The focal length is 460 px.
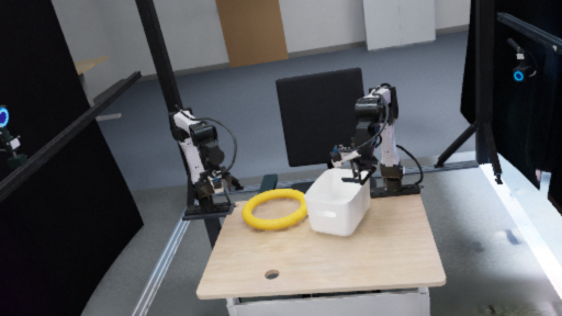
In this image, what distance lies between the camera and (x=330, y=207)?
1.607 meters

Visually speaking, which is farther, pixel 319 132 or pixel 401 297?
pixel 319 132

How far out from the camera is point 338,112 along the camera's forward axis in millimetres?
2343

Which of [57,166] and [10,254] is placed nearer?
[10,254]

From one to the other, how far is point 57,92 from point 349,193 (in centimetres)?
175.3

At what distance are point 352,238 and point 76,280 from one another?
159.2 centimetres

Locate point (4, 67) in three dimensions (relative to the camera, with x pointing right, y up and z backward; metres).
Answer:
(-1.328, 0.435, -2.202)

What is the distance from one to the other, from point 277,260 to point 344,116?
0.999 meters

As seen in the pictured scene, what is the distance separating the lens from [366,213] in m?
1.769

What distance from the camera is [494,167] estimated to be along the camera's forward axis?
2.823 m

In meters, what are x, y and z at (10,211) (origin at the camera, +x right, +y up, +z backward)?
(-1.228, -0.242, -2.078)

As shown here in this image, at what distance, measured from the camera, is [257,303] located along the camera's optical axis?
1.711 metres

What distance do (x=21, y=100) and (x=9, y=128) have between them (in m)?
0.182

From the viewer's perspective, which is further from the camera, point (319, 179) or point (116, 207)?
point (116, 207)

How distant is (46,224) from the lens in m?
2.298

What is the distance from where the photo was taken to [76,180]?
2.594 meters

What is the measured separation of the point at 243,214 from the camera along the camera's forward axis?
1849 mm
